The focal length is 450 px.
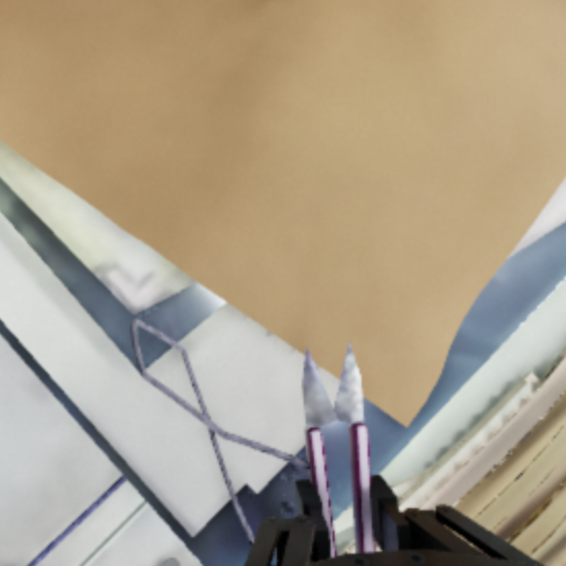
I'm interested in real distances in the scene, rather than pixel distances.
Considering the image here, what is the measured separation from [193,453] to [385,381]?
101 mm

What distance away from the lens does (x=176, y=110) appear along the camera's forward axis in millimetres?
217

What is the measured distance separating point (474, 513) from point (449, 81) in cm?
21.9

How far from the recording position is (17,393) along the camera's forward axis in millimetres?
238

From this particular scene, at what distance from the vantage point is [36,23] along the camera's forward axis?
199 mm

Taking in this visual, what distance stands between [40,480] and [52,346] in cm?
7.9

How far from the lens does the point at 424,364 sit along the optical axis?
0.24 metres

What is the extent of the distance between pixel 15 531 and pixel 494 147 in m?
0.32

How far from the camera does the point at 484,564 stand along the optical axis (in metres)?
0.13

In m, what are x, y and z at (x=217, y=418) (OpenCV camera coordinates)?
(-0.036, 0.062, 0.231)

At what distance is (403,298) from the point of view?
0.24m

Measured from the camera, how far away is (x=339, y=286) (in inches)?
9.11

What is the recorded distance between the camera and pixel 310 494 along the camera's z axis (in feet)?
0.57

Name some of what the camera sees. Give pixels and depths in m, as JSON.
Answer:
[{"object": "pink thread snips", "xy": [362, 513], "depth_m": 0.183}]

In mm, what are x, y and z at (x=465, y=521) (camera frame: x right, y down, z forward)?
(53, 70, 159)
